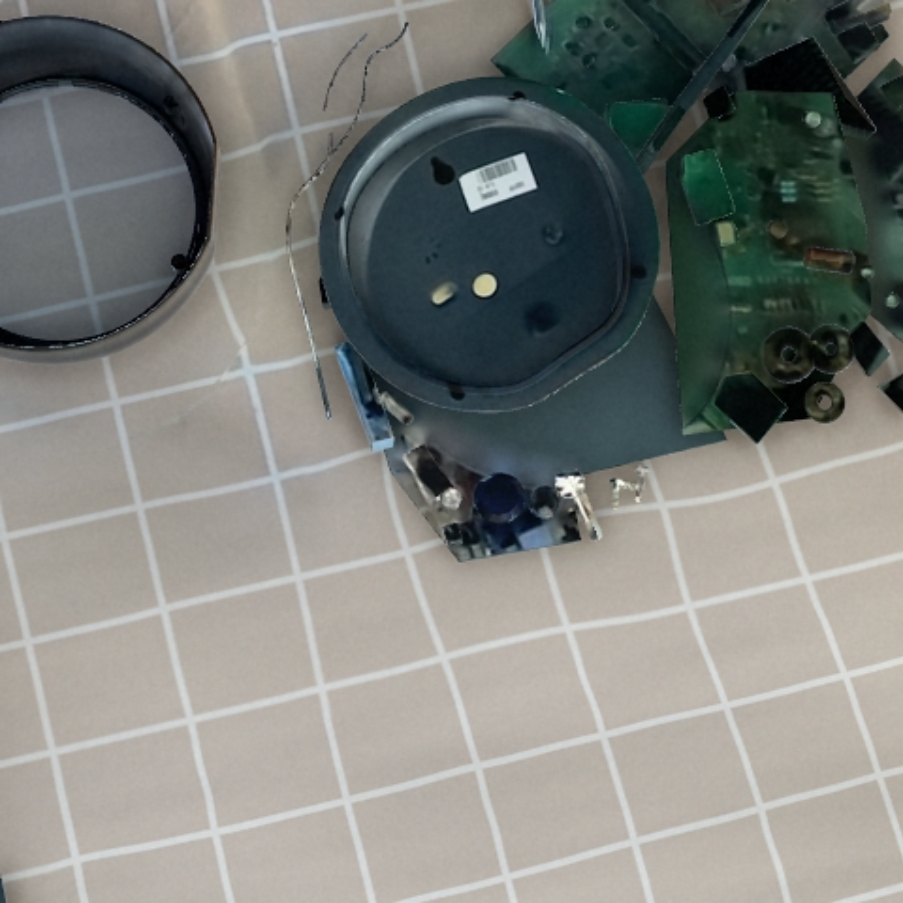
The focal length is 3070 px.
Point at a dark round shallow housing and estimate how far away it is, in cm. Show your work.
Location: (476, 264)
Opposite edges: (344, 332), (630, 154)
Size in the image = sqrt((630 - 344)^2 + (332 - 154)^2) = 337 px
Physical size ≈ 13.0 cm
Distance = focal length * physical size / size in the image = 3070 * 13.0 / 337 = 118.4 cm
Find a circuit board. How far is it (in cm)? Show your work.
Location: (736, 275)
Opposite edges: (764, 56), (786, 421)
Size in the image = sqrt((786 - 764)^2 + (421 - 56)^2) = 366 px
Physical size ≈ 14.5 cm
Distance = focal length * physical size / size in the image = 3070 * 14.5 / 366 = 121.6 cm
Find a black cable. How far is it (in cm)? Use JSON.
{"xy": [689, 98], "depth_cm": 120.9}
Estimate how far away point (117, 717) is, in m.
1.18
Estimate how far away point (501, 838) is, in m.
1.17
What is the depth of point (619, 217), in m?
1.18
